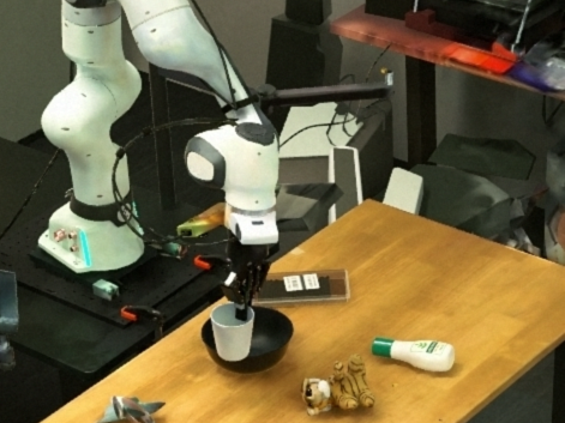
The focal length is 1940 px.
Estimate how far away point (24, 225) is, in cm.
410.4
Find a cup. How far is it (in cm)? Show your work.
Location: (226, 334)
Edges: (213, 331), (251, 331)
Size in the image = 251 − 213 = 38 px
True size ≈ 6.7 cm
Distance = focal length × true size ÷ size in the image = 1940 × 6.7 ÷ 38 = 342.1 cm
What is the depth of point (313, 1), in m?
5.100
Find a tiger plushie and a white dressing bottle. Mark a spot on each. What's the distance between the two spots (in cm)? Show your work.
Tiger plushie: pixel (336, 390), depth ≈ 345.0 cm
White dressing bottle: pixel (434, 355), depth ≈ 351.9 cm
Difference in the image plane ≈ 19.6 cm
Depth difference = 351.9 − 345.0 = 6.9 cm
Distance = √(difference in the image plane² + depth difference²) = √(19.6² + 6.9²) = 20.8 cm
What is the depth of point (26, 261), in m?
3.980
